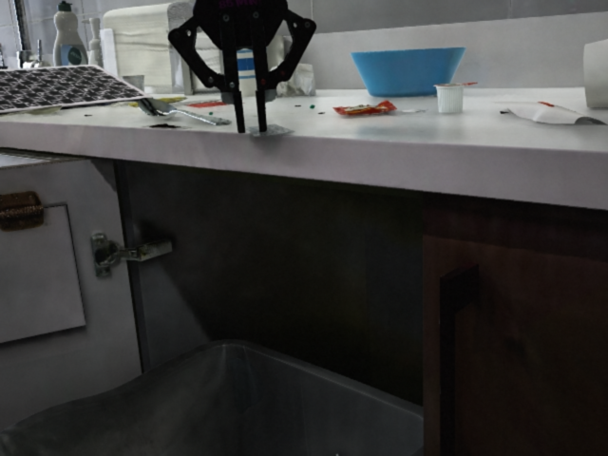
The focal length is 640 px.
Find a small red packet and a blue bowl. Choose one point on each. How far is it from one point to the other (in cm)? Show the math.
Small red packet: pixel (386, 106), depth ≈ 72.5 cm
Blue bowl: pixel (396, 79), depth ≈ 91.8 cm
Offset across the image ≈ 8.6 cm
Depth offset = 91.8 - 72.5 = 19.3 cm
Straight-line distance = √(offset across the image² + depth offset²) = √(8.6² + 19.3²) = 21.1 cm
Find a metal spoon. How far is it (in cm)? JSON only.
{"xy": [168, 110], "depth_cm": 80.6}
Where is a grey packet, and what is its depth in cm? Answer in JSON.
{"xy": [273, 127], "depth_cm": 61.6}
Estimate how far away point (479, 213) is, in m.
0.49
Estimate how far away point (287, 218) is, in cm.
108.9
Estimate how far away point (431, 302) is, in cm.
54.3
